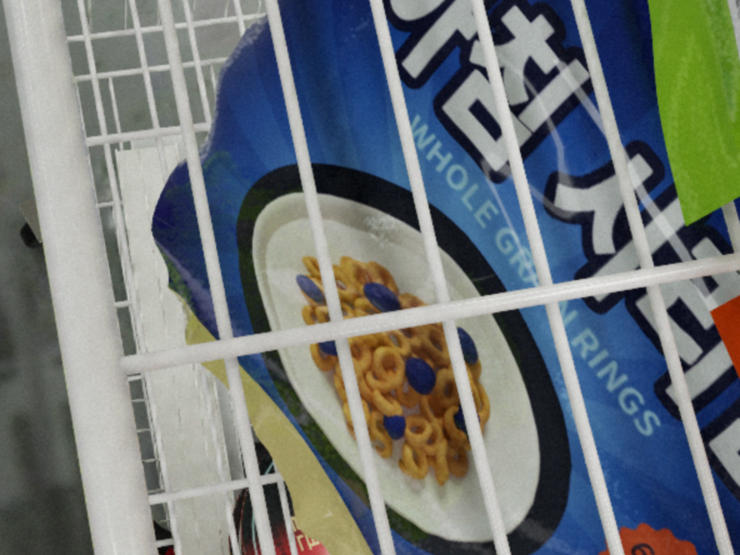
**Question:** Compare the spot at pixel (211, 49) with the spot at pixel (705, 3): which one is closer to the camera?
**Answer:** spot at pixel (705, 3)

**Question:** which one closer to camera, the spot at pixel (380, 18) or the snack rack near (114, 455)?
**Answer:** snack rack near (114, 455)

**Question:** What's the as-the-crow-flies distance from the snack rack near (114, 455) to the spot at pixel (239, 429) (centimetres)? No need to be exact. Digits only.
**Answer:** 3

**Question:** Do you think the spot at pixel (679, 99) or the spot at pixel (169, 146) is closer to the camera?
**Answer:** spot at pixel (679, 99)

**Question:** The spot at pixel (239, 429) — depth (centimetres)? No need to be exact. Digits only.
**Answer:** 25

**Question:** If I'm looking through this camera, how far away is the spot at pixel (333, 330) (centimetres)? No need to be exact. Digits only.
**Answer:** 25

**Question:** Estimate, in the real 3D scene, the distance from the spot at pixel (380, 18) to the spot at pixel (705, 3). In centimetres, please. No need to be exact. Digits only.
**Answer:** 7

